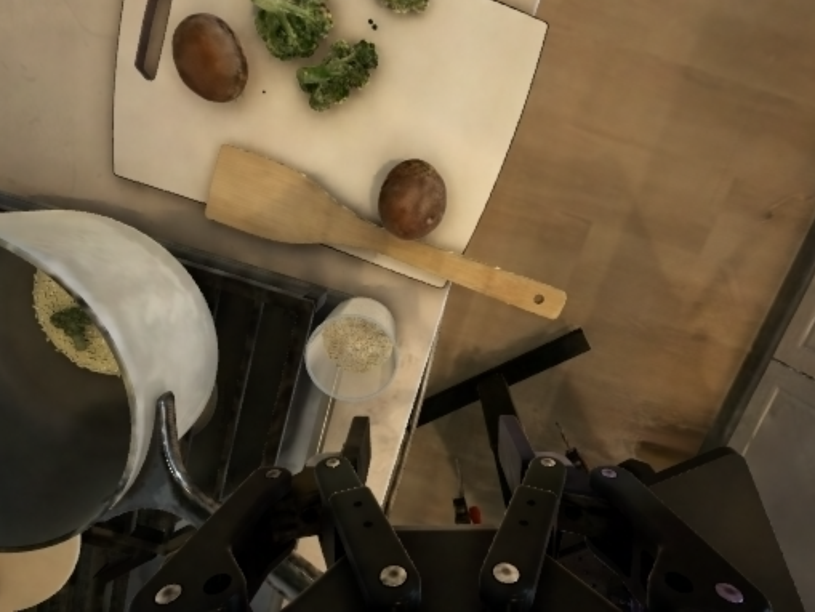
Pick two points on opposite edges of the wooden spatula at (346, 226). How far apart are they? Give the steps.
True size: about 29.6 cm
Opposite edges: (212, 179), (563, 304)
Size in pixels = sqrt((563 - 212)^2 + (304 - 179)^2) = 373 px
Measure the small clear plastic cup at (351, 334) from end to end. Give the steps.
True size: about 8.3 cm
Opposite edges: (351, 297), (351, 402)
Size in pixels = 402 - 297 = 105 px
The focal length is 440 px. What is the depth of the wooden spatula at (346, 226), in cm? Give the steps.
Depth = focal length * true size / size in pixels = 440 * 29.6 / 373 = 34.9 cm
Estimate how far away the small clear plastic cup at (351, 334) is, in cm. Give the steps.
Depth = focal length * true size / size in pixels = 440 * 8.3 / 105 = 34.8 cm
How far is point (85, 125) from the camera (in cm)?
36.0
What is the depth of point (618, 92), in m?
1.202
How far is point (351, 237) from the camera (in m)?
0.357
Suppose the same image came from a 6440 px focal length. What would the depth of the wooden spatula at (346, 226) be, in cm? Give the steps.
Depth = focal length * true size / size in pixels = 6440 * 29.6 / 373 = 511.1 cm
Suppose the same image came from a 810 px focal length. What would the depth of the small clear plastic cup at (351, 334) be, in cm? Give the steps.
Depth = focal length * true size / size in pixels = 810 * 8.3 / 105 = 64.0 cm
